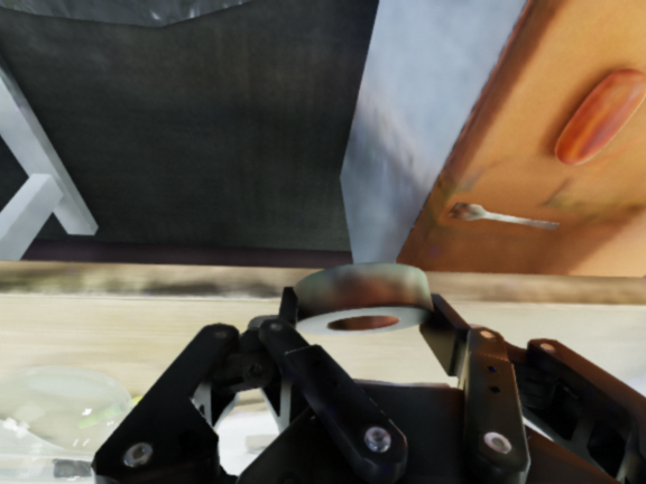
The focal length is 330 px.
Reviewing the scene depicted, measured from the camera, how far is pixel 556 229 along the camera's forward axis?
426mm

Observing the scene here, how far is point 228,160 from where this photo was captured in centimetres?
95.9

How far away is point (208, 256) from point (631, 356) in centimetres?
114.2

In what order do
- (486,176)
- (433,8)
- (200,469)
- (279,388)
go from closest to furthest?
1. (200,469)
2. (279,388)
3. (486,176)
4. (433,8)

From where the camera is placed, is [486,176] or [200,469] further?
[486,176]

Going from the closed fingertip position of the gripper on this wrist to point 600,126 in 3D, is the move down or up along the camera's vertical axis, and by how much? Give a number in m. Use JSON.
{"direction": "up", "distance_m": 0.131}

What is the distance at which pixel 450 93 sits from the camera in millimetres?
376

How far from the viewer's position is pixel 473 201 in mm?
378

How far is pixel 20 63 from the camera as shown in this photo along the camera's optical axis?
718 mm

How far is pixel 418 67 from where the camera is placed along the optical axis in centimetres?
46.3

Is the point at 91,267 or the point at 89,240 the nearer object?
the point at 91,267

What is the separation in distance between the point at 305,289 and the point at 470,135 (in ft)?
0.908

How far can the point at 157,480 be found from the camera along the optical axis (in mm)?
61

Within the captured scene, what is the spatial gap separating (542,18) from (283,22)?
60.8 cm

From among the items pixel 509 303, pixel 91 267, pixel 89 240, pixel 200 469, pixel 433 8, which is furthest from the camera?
pixel 89 240

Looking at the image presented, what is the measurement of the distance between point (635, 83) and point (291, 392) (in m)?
0.347

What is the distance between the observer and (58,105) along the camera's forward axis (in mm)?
797

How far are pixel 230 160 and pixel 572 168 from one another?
0.828 meters

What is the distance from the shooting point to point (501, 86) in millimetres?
291

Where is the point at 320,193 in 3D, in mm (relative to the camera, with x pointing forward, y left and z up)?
(1082, 15, 162)

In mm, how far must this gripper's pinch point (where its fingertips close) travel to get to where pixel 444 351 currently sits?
48

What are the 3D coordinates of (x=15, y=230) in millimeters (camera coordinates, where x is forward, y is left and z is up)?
(769, 764, 29)

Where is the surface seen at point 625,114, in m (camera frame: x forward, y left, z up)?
(0.284, -0.250, 0.106)

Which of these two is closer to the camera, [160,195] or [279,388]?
[279,388]

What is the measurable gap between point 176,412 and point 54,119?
1.069m

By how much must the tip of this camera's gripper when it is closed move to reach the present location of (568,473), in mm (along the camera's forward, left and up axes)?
(-99, -34, -18)

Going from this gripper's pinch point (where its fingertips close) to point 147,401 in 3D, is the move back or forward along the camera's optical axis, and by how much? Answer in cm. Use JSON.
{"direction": "back", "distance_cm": 9.4}
